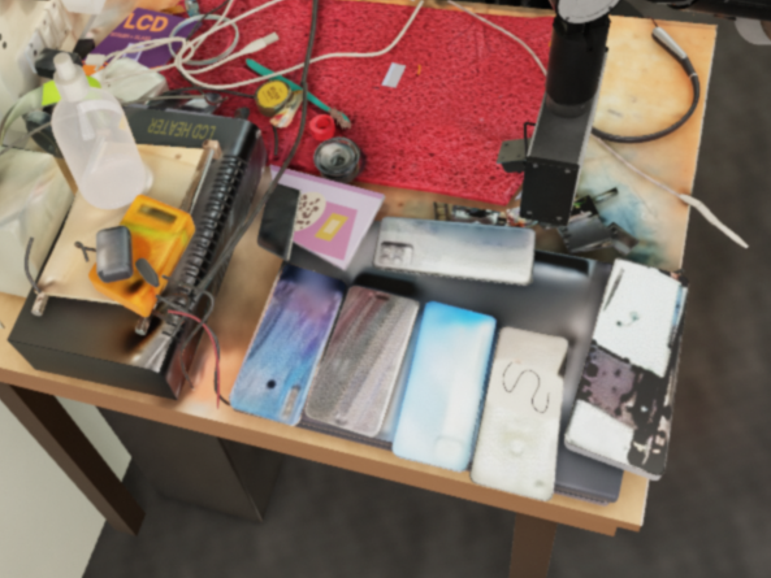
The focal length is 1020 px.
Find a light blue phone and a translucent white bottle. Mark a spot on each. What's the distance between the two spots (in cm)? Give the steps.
Light blue phone: pixel (442, 408), depth ≈ 103.9 cm
Translucent white bottle: pixel (102, 156), depth ≈ 108.6 cm
Difference in the image plane ≈ 43.9 cm
Depth difference = 108.6 − 103.9 = 4.7 cm
Distance = √(difference in the image plane² + depth difference²) = √(43.9² + 4.7²) = 44.2 cm
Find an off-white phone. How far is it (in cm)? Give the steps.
Location: (528, 450)
Edges: (483, 405), (560, 420)
Size in the image = √((560 − 483)² + (420 − 405)²) = 78 px
Real size ≈ 7.5 cm
Depth = focal length × real size ÷ size in the image = 1020 × 7.5 ÷ 78 = 98.1 cm
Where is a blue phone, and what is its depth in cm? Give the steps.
Location: (271, 394)
Edges: (256, 333), (322, 356)
Size in the image = √((322 − 256)² + (356 − 333)²) = 70 px
Real size ≈ 8.0 cm
Depth = focal length × real size ÷ size in the image = 1020 × 8.0 ÷ 70 = 116.6 cm
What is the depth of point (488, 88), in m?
1.28
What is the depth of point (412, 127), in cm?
127.0
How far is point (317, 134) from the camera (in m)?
1.28
